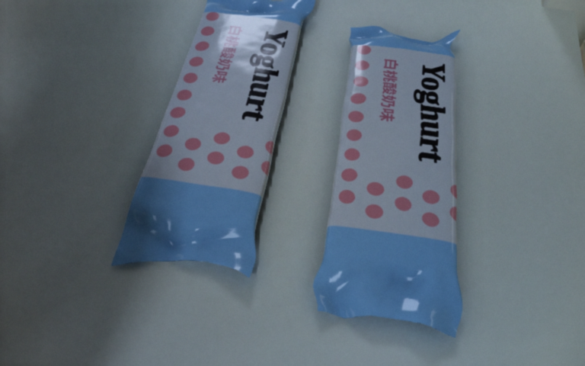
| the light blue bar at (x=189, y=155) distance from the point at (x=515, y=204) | 12.3cm |
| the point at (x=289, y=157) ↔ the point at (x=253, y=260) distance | 4.9cm |
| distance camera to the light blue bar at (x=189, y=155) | 23.1cm |
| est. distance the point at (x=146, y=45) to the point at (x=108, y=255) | 10.6cm |
